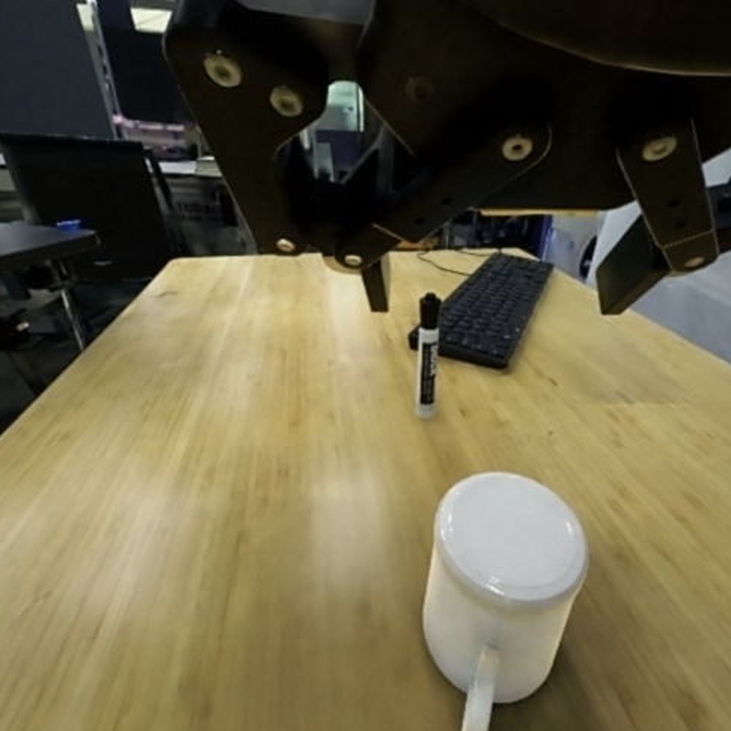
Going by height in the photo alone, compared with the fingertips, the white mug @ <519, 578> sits lower.
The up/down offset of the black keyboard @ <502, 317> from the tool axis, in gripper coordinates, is 5.6 inches up.
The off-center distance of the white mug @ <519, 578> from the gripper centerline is 0.3 inches to the right.
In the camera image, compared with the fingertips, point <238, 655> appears lower.
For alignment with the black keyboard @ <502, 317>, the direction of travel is right.
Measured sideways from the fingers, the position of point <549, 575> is 0.8 inches to the right.
